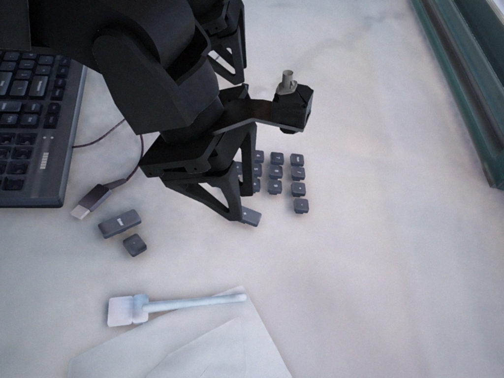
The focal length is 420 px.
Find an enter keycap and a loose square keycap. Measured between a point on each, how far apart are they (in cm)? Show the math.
Enter keycap: pixel (129, 218), depth ≈ 39.7 cm
Loose square keycap: pixel (136, 245), depth ≈ 38.1 cm
Gap across the image ≈ 2.5 cm
Depth gap = 39.7 − 38.1 = 1.6 cm
Total distance = √(gap across the image² + depth gap²) = √(2.5² + 1.6²) = 3.0 cm
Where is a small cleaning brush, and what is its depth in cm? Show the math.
Location: (130, 307)
Opposite edges: (108, 312), (246, 298)
Apparent size = √((246 − 108)² + (312 − 298)²) = 139 px
Actual size ≈ 11.6 cm
Distance = focal length × actual size / apparent size = 420 × 11.6 / 139 = 35.1 cm
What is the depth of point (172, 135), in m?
0.33
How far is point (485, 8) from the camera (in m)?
0.71
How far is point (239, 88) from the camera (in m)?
0.37
